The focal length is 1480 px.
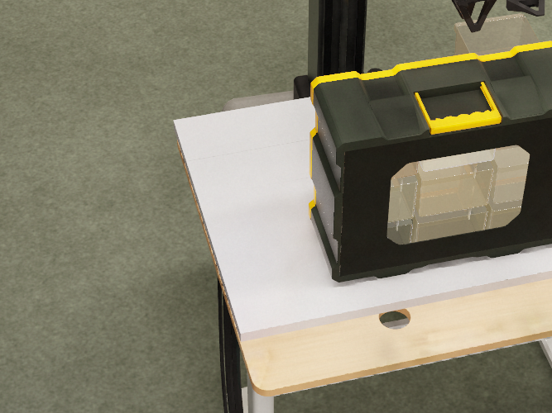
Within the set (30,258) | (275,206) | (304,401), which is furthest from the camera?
(30,258)

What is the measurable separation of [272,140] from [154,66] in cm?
117.7

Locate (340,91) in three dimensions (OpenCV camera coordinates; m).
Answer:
(0.096, -0.172, 2.200)

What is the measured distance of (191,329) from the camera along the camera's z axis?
3.104 meters

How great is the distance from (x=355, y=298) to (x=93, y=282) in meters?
1.011

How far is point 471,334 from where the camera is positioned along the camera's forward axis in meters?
2.305

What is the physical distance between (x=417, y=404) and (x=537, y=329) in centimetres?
69.8

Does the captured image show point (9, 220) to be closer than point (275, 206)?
No

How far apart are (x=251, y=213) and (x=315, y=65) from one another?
29.28 inches

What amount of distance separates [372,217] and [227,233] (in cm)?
29.1

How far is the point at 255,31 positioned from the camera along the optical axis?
3.795m

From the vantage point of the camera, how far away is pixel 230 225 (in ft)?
8.016

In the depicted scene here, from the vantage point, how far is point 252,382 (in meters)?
2.247

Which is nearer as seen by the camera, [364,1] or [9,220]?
[364,1]

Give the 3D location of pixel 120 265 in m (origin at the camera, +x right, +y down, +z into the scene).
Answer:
(-0.338, 0.129, 3.232)

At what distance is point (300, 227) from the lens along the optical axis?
2.439 meters

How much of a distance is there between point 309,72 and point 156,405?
0.793 meters

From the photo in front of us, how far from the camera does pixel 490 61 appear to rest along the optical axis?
2.261 meters

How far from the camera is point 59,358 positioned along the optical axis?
3.052 m

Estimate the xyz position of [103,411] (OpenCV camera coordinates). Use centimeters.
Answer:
(-34.4, 40.9, 295.8)

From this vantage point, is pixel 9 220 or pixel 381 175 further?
pixel 9 220

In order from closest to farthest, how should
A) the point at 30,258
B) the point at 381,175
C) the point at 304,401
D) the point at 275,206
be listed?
the point at 381,175 < the point at 275,206 < the point at 304,401 < the point at 30,258

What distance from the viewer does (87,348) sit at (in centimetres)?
307.2
